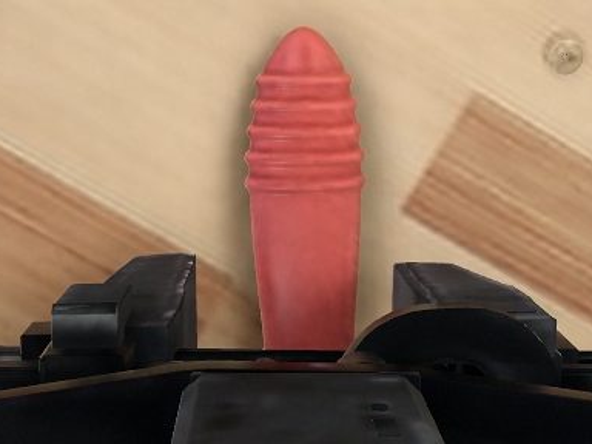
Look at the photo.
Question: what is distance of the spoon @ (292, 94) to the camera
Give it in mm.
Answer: Roughly 180 millimetres.

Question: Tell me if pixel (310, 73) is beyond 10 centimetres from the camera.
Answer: Yes

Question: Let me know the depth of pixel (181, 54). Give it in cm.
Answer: Somewhere near 19.0 centimetres.

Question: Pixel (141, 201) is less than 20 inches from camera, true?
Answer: Yes

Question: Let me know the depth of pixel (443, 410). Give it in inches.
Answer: Close to 4.4 inches.

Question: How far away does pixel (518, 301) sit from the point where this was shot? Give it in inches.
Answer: Roughly 5.3 inches.

